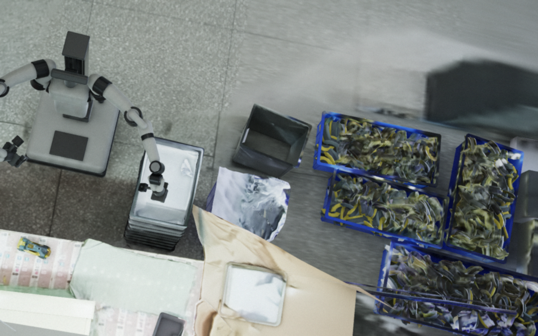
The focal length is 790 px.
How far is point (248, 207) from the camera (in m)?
4.474
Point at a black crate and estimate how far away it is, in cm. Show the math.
Location: (146, 226)
Opposite edges: (128, 218), (183, 232)
Span in the image = sqrt((183 - 128)**2 + (232 - 218)**2) = 57 px
Actual span ~ 29.7 cm
Distance from the camera = focal length * actual span / span in the image = 790 * 29.7 / 57 = 411.6 cm
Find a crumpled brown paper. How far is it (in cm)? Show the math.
Location: (209, 327)
Opposite edges: (195, 333), (218, 313)
Span in the image = sqrt((218 - 195)**2 + (333 - 313)**2) = 30 px
Actual span ~ 15.1 cm
Distance from the camera = focal length * actual span / span in the image = 790 * 15.1 / 30 = 397.6 cm
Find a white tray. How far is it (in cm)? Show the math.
Location: (242, 296)
Opposite edges: (221, 288), (283, 299)
Span in the image = sqrt((283 - 221)**2 + (299 - 288)**2) = 63 px
Actual span ~ 33.9 cm
Distance from the camera = focal length * actual span / span in the image = 790 * 33.9 / 63 = 425.1 cm
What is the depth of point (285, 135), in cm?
513.6
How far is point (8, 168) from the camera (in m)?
4.821
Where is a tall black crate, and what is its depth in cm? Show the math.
Location: (296, 131)
Opposite edges: (243, 131), (302, 154)
Span in the image = sqrt((302 - 243)**2 + (154 - 131)**2) = 63 px
Actual span ~ 39.4 cm
Distance from the camera = focal length * actual span / span in the image = 790 * 39.4 / 63 = 494.1 cm
